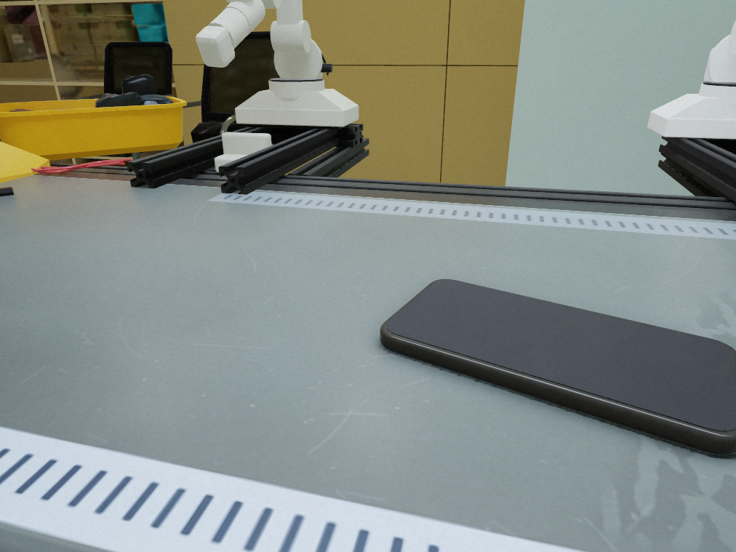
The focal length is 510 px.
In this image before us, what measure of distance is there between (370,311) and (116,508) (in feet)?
0.537

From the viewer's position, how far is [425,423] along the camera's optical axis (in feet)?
0.686

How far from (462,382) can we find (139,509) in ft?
0.456

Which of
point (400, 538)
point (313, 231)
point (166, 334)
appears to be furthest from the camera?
point (313, 231)

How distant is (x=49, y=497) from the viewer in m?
0.176

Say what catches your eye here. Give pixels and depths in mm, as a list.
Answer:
- phone (692,399): 207 mm

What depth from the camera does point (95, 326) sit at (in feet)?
0.931

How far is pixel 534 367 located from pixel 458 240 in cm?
19.2

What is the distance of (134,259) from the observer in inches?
14.71

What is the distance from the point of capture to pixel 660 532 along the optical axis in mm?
162

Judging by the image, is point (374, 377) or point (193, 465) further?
point (374, 377)

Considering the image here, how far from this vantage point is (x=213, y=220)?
1.498ft

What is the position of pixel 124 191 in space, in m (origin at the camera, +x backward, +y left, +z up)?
(-0.550, 0.263, 0.091)

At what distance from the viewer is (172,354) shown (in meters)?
0.257

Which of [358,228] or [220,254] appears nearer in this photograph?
[220,254]

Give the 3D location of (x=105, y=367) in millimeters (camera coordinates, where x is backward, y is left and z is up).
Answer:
(-247, 127, -44)

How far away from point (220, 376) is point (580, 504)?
0.160m

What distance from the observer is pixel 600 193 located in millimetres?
549
